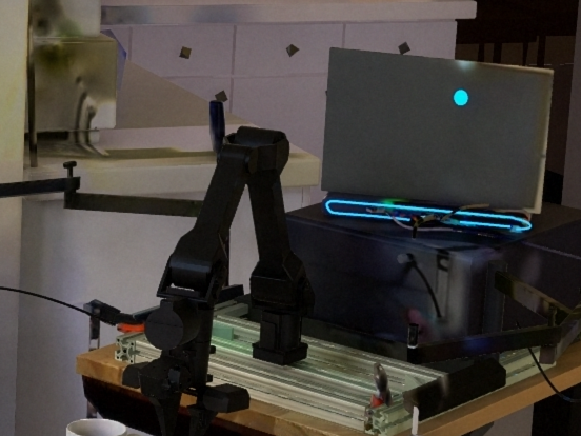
### Roughly how far is the point at (488, 181) from the open laptop seen at (454, 159) in the actual scene? In feet, please. Tell me briefly.
Just about 0.2 ft.

### Farther one, the open laptop seen at (454, 159) or the point at (166, 355)? Tell me briefly.
Probably the open laptop seen at (454, 159).

### Along the viewing direction, how far away is the point at (287, 364)? In feet, please. Tell me briefly.
12.5 ft, roughly.

### Which has the lower depth value, the point at (155, 317) or the point at (488, 181)? Tell me briefly.
Closer: the point at (155, 317)

### Does the point at (169, 368) or the point at (446, 116) sit farther from the camera? Answer in a sentence.
The point at (446, 116) lies farther out.

### Need depth of the point at (527, 274) from the camera. In feet, please. Tell me briefly.
About 13.0 ft.

